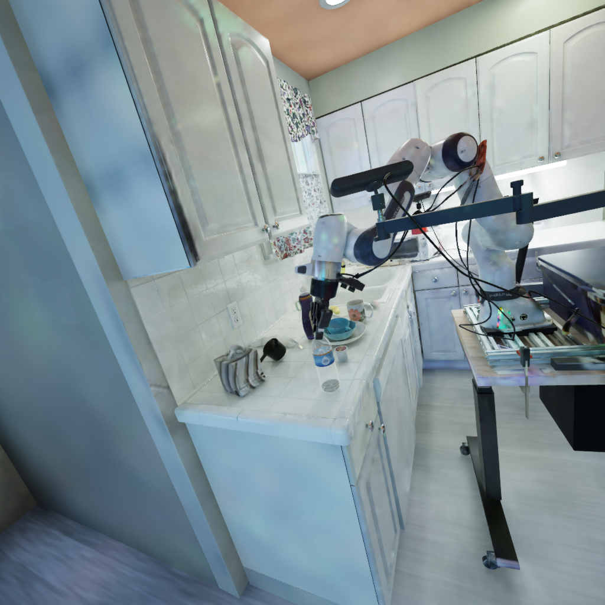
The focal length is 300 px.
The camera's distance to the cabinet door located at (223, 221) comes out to 89 centimeters.
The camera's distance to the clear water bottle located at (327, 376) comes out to 90 centimeters.
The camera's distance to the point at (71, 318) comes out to 104 centimeters.
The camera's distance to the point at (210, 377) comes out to 121 centimeters.
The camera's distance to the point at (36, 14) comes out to 71 centimeters.
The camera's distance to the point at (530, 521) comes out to 129 centimeters.
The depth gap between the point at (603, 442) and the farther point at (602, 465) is 44 centimeters.
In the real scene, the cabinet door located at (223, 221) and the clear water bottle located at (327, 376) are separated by 56 centimeters, point to point.
